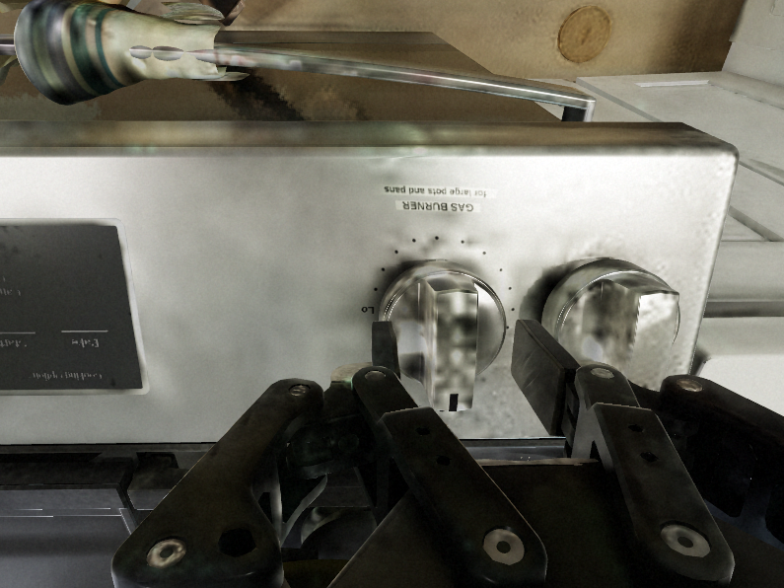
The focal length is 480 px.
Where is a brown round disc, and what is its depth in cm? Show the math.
Position in the image: (577, 34)
Endpoints: (567, 16), (601, 51)
Apparent size = √((601 − 567)² + (51 − 16)²) = 49 px
Actual size ≈ 10.3 cm
Distance = focal length × actual size ÷ apparent size = 480 × 10.3 ÷ 49 = 100.9 cm
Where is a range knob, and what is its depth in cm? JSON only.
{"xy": [434, 309], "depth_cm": 16.7}
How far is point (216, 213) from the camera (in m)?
0.194
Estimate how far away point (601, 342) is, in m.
0.188
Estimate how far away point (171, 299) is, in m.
0.205
